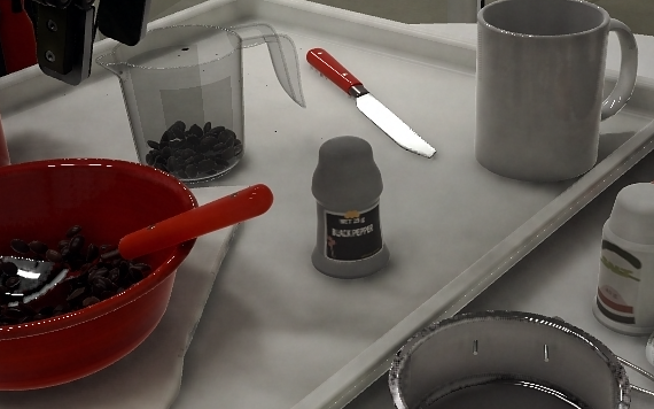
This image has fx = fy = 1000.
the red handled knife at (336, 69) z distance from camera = 790 mm.
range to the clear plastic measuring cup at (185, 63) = 684 mm.
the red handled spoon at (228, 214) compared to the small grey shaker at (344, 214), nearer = The red handled spoon.
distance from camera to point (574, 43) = 587 mm.
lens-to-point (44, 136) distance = 732 mm.
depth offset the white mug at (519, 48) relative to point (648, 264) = 118 mm.
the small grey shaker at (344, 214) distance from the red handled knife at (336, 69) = 283 mm.
